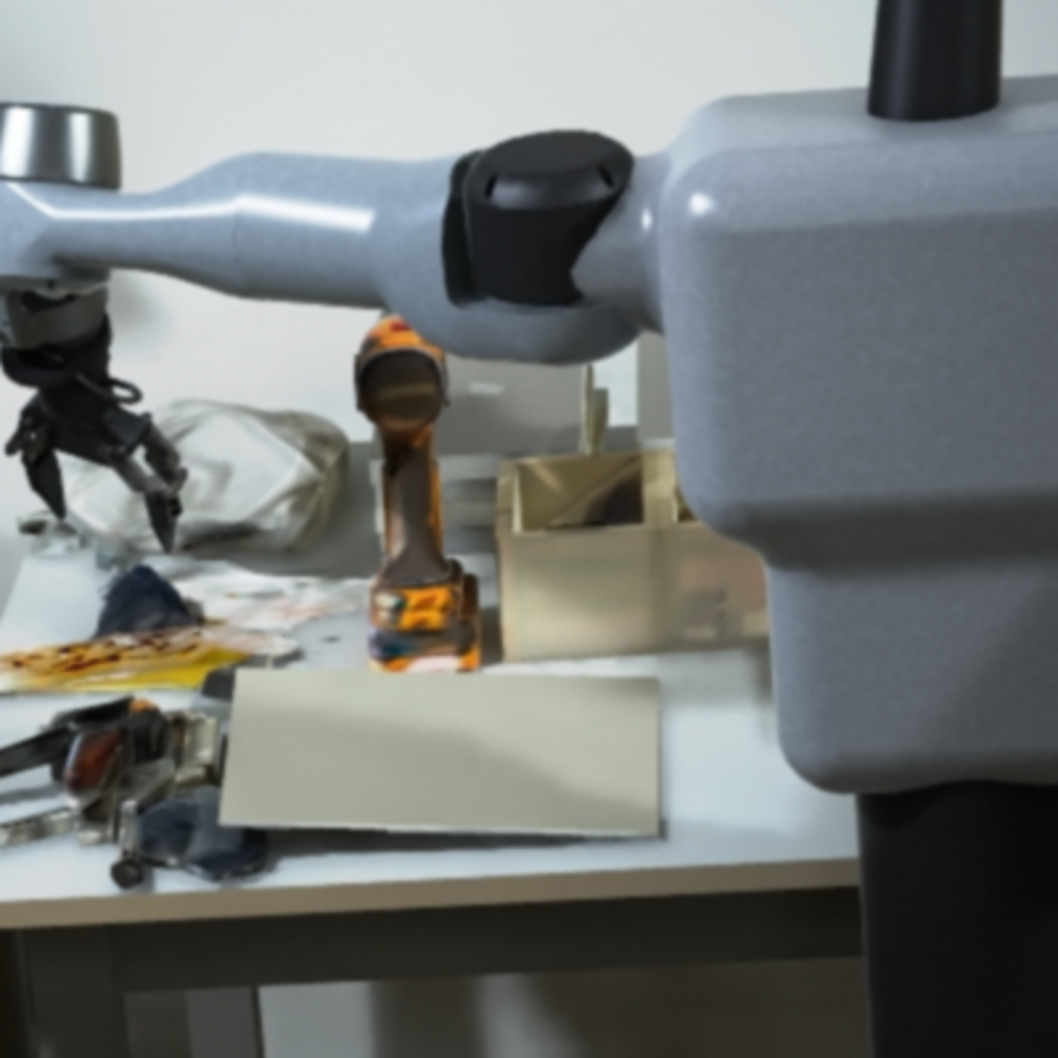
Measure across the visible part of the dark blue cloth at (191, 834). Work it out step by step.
Actual size ≈ 8.2 cm
Edges: (137, 834), (267, 834)
Size in the image = 267 − 137 = 130 px
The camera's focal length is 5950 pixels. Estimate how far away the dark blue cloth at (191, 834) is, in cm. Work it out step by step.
Depth = focal length × actual size / size in the image = 5950 × 8.2 / 130 = 375.3 cm
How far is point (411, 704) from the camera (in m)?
3.846
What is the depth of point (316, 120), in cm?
455.6
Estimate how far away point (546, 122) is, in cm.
453.9
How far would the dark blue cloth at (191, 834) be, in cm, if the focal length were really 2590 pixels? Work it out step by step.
Depth = focal length × actual size / size in the image = 2590 × 8.2 / 130 = 163.4 cm
